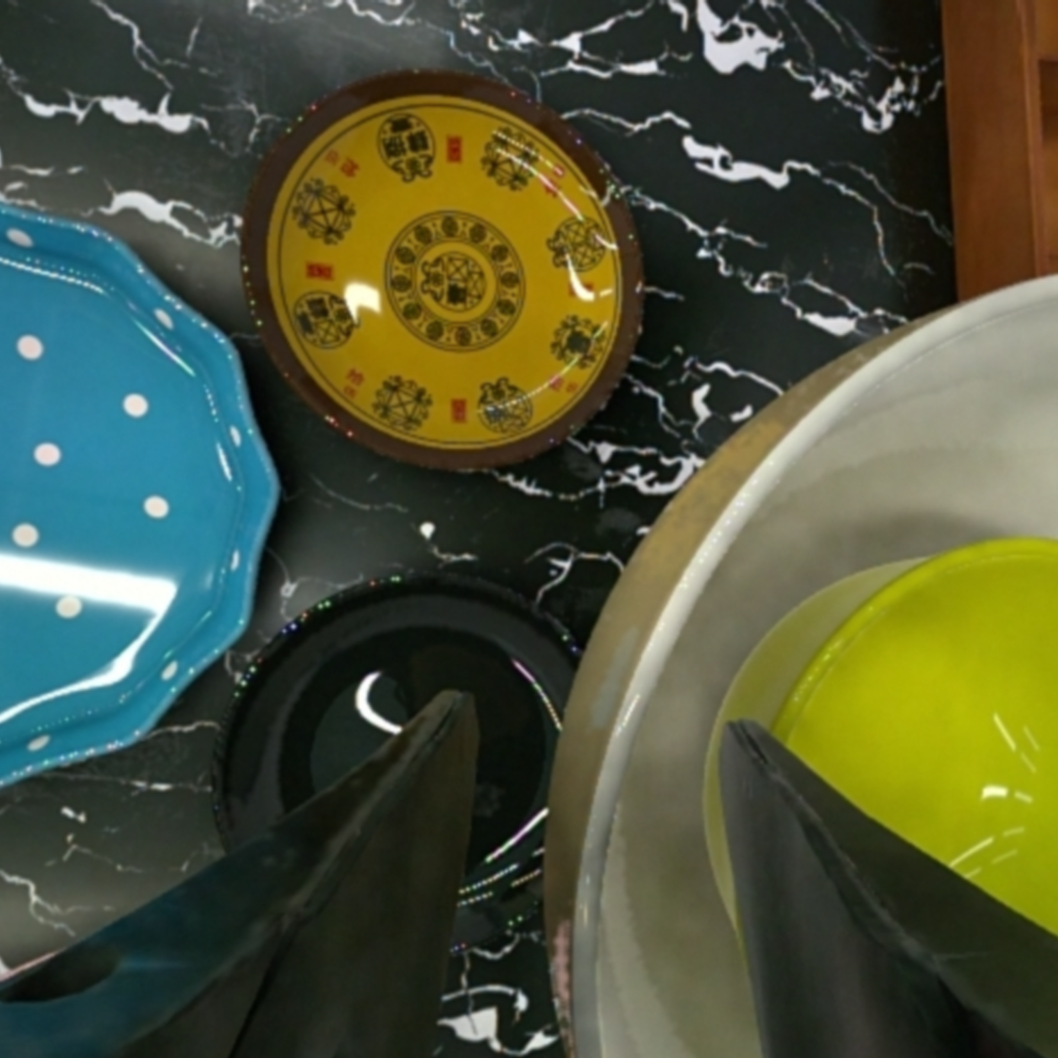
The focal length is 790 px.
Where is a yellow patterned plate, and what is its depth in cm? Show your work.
Pixel: (442, 291)
Opposite edges: (293, 120), (591, 417)
Size in pixels = √((591 - 293)² + (417 - 120)²) = 421 px
Actual size ≈ 15.3 cm
Depth = focal length · actual size / size in pixels = 790 · 15.3 / 421 = 28.7 cm
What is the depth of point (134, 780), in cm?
29.7
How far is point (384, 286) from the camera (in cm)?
31.2
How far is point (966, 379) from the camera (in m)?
0.155
